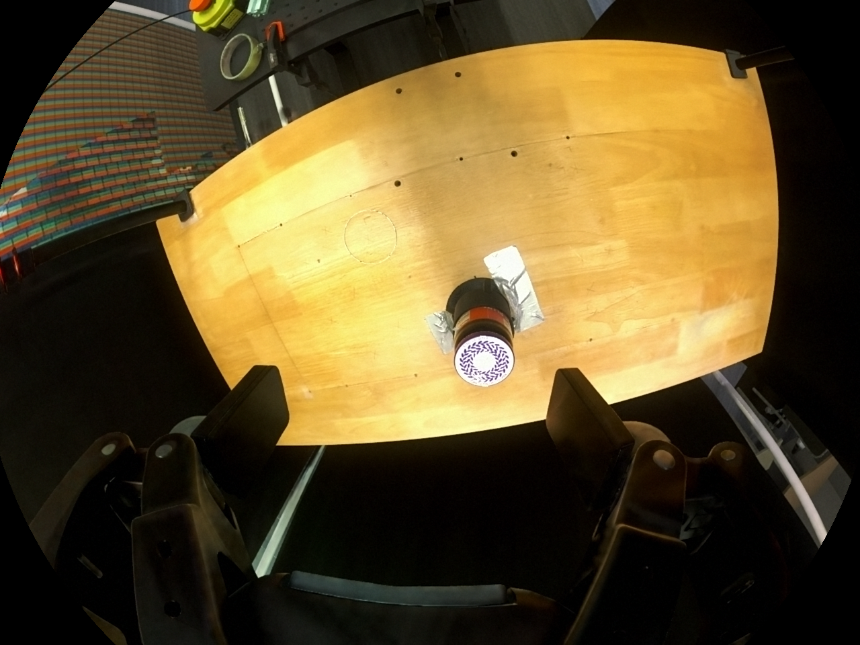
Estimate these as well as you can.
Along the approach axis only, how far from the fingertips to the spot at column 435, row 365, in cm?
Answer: 35.4
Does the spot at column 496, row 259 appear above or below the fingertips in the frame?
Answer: above
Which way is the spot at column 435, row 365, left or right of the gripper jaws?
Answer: right
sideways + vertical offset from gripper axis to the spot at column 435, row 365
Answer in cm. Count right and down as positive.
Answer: (+1.4, +18.7)
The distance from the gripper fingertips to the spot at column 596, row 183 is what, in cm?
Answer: 39.3
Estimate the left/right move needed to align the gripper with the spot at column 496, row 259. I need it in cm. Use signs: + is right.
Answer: +9.6
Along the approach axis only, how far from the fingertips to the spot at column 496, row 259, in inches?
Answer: 12.9
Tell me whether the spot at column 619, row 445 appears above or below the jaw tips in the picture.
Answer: below
